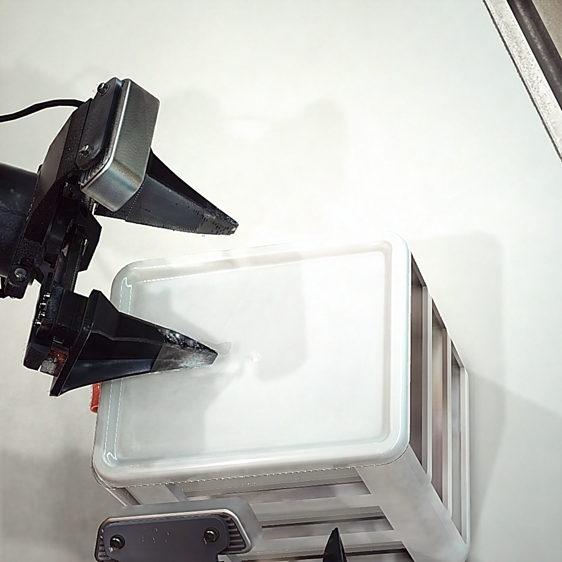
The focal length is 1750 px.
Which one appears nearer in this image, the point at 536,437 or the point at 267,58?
the point at 536,437

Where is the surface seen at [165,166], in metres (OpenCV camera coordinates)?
(-0.064, -0.064, 0.980)

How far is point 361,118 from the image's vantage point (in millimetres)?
1191

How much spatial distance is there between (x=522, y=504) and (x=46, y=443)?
1.037 feet

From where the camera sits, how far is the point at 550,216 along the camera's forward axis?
1.107 metres

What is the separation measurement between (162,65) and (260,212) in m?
0.161

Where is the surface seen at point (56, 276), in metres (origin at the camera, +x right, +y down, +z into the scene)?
(-0.115, -0.002, 0.900)

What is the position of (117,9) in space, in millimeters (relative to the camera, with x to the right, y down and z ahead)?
(-122, -203, 1310)

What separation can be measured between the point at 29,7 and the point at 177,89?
163 millimetres

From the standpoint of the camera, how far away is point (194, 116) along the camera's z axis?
4.054 feet

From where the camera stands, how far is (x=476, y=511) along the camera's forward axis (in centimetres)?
102.1

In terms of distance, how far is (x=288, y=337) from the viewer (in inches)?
36.74

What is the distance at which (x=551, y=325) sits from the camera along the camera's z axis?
106.8 centimetres

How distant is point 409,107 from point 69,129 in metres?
0.351

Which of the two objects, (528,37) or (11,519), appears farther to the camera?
(528,37)

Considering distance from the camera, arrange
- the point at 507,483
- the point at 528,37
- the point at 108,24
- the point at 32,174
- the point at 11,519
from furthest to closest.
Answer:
the point at 108,24, the point at 528,37, the point at 11,519, the point at 507,483, the point at 32,174

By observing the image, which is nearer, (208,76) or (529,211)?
(529,211)

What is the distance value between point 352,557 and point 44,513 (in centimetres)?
21.4

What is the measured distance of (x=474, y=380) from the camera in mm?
1065

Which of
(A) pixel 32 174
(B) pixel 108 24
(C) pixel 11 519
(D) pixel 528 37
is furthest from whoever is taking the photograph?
(B) pixel 108 24

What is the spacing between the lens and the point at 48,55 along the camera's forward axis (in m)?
1.308

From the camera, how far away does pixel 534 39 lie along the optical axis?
46.56 inches

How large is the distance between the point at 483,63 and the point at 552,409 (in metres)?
0.266
